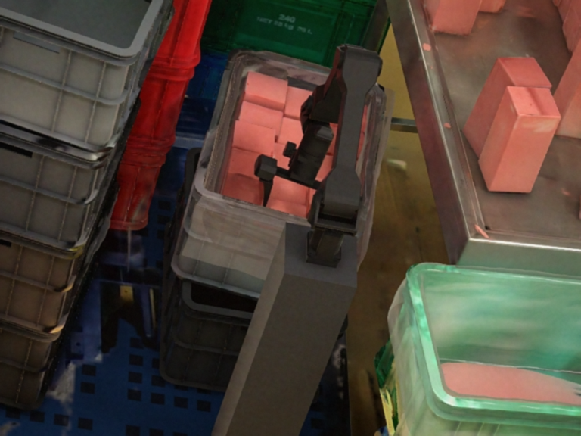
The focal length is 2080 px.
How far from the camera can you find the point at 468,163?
163.55 inches

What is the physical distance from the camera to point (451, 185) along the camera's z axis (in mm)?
4082

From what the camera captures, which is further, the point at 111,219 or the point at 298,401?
the point at 111,219

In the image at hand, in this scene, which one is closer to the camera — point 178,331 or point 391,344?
point 391,344

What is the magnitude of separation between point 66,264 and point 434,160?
776mm

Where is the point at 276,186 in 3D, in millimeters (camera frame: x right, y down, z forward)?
(-29, -65, 4330)

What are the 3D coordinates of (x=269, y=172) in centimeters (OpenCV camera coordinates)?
(-4.2, -9.1, 416.1)

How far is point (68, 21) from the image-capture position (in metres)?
4.047

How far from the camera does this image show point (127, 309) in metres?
4.566

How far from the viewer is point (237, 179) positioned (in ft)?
14.129

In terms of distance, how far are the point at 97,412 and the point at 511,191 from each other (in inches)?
38.50

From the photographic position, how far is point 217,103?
14.363 ft

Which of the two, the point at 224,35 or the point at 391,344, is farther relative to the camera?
the point at 224,35

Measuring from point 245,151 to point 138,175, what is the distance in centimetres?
38.3

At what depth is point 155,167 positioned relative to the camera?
462.7 cm

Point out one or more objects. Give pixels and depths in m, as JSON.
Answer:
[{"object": "pink block", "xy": [504, 151], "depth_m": 4.030}]

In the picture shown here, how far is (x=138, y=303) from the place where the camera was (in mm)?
4589

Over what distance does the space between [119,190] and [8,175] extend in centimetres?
82.2
